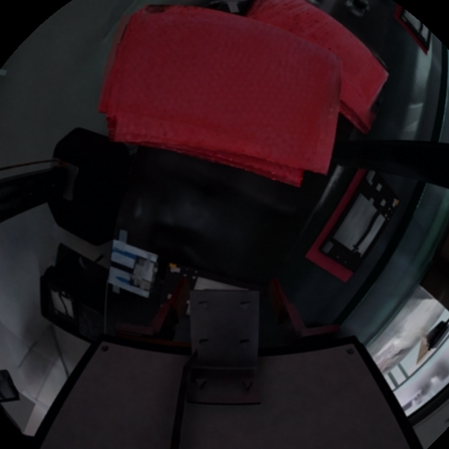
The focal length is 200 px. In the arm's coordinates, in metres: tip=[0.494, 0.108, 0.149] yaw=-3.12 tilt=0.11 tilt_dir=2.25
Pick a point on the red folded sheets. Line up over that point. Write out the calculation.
Red folded sheets: pixel (247, 94)
Where the gripper would land: (222, 215)
Error right in the image: about 0.028 m
Error up in the image: about 0.193 m
Image right, in the arm's axes = (cos(yaw), sin(yaw)) = (cos(-3.12), sin(-3.12)) = (-1.000, -0.022)
Image up, in the arm's axes = (-sin(yaw), cos(yaw)) = (0.022, -1.000)
Move = error right * image right + error up * image up = 0.028 * (-1.000, -0.022) + 0.193 * (0.022, -1.000) = (-0.024, -0.194) m
Target = tip + move = (0.494, 0.108) + (-0.024, -0.194) = (0.470, -0.086) m
Distance to move = sqrt((-0.024)^2 + (-0.194)^2) = 0.195 m
Lined up to begin with (within 0.02 m)? 0.195 >= 0.02, so no
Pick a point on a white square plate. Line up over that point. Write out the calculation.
White square plate: pixel (138, 276)
Where the gripper would land: (222, 215)
Error right in the image: about -0.204 m
Error up in the image: about -0.140 m
Image right, in the arm's axes = (cos(yaw), sin(yaw)) = (cos(-3.12), sin(-3.12)) = (-1.000, -0.022)
Image up, in the arm's axes = (-sin(yaw), cos(yaw)) = (0.022, -1.000)
Move = error right * image right + error up * image up = -0.204 * (-1.000, -0.022) + (-0.140) * (0.022, -1.000) = (0.201, 0.144) m
Target = tip + move = (0.494, 0.108) + (0.201, 0.144) = (0.695, 0.252) m
Distance to move = sqrt(0.201^2 + 0.144^2) = 0.247 m
Lined up to begin with (within 0.02 m)? 0.247 >= 0.02, so no
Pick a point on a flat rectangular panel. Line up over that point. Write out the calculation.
Flat rectangular panel: pixel (334, 245)
Where the gripper would land: (222, 215)
Error right in the image: about 0.266 m
Error up in the image: about -0.072 m
Image right, in the arm's axes = (cos(yaw), sin(yaw)) = (cos(-3.12), sin(-3.12)) = (-1.000, -0.022)
Image up, in the arm's axes = (-sin(yaw), cos(yaw)) = (0.022, -1.000)
Move = error right * image right + error up * image up = 0.266 * (-1.000, -0.022) + (-0.072) * (0.022, -1.000) = (-0.268, 0.066) m
Target = tip + move = (0.494, 0.108) + (-0.268, 0.066) = (0.226, 0.174) m
Distance to move = sqrt((-0.268)^2 + 0.066^2) = 0.276 m
Lined up to begin with (within 0.02 m)? 0.276 >= 0.02, so no
